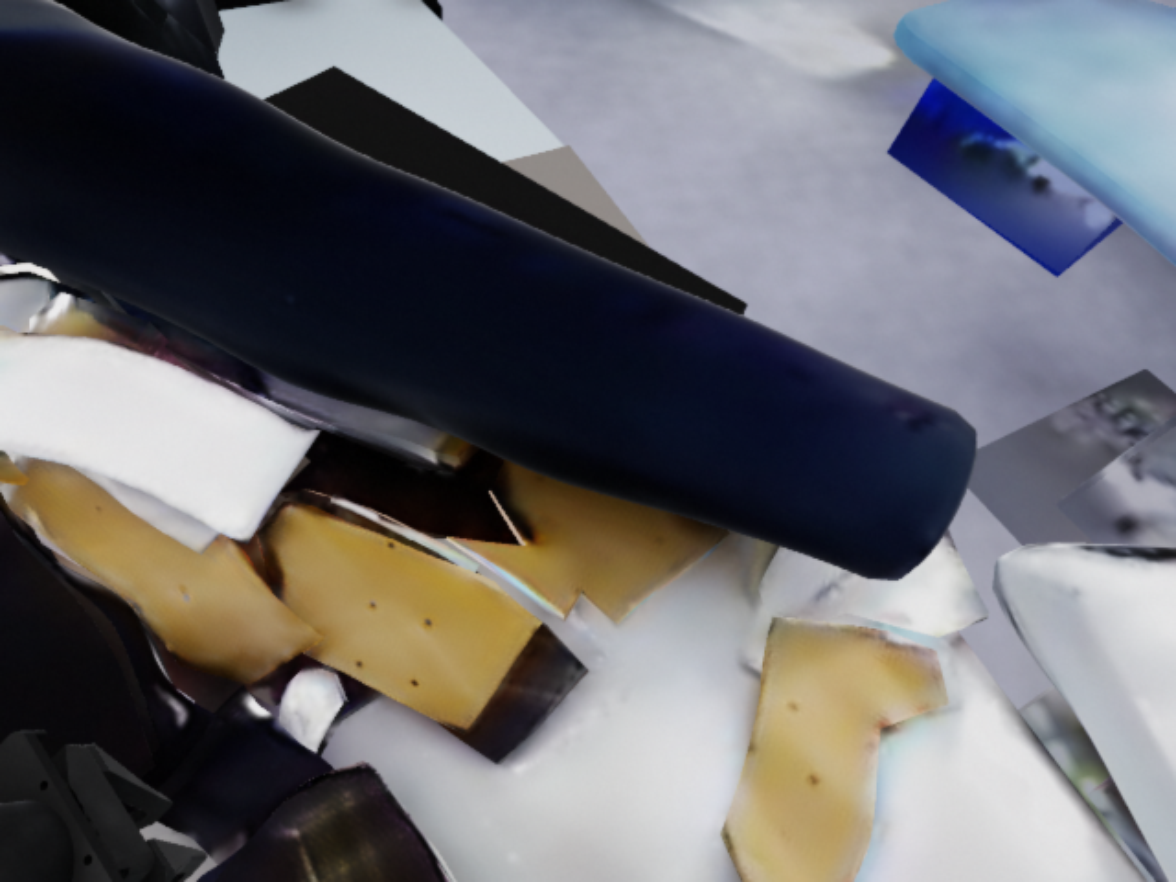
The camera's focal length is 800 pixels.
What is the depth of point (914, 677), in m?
0.61
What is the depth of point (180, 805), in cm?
50.8
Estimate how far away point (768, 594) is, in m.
0.65
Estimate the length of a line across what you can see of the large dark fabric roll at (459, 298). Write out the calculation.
Real span ≈ 15.2 cm
Edges: (405, 418), (499, 211)
Span in the image = √((499 - 405)² + (418 - 211)²) = 227 px
